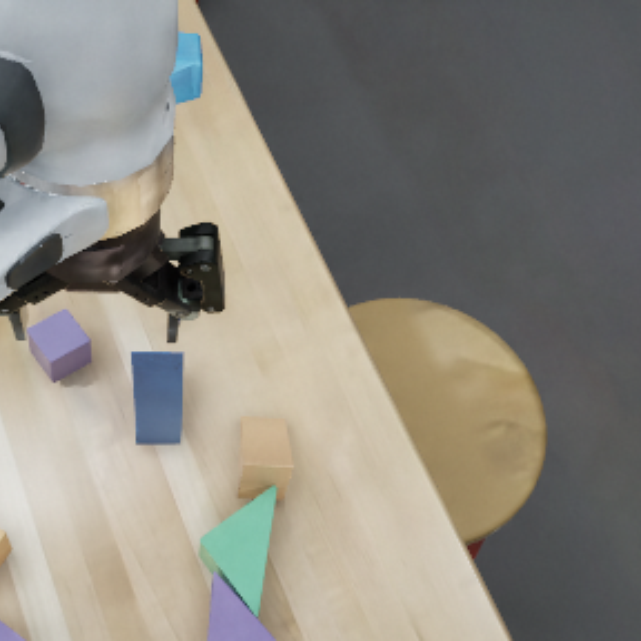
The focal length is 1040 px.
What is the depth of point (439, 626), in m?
0.806
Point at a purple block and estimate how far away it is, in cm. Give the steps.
Location: (61, 346)
Edge pixels: (44, 319), (75, 371)
Apparent span = √((75 − 44)² + (371 − 319)²) = 61 px
Physical span ≈ 5.1 cm
Depth = focal length × physical span / apparent span = 1040 × 5.1 / 61 = 87.0 cm
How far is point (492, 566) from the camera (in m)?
1.924
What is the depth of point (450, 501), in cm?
123.5
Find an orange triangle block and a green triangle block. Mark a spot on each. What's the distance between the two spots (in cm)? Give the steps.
Orange triangle block: at (270, 439), depth ≈ 82.1 cm
Green triangle block: at (237, 544), depth ≈ 77.4 cm
Difference across the image ≈ 7.6 cm
Depth difference = 82.1 − 77.4 = 4.7 cm
Total distance = √(difference across the image² + depth difference²) = √(7.6² + 4.7²) = 8.9 cm
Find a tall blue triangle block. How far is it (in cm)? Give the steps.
Location: (150, 377)
Edge pixels: (134, 398), (182, 398)
Apparent span = 182 − 134 = 48 px
Physical span ≈ 3.6 cm
Depth = focal length × physical span / apparent span = 1040 × 3.6 / 48 = 78.0 cm
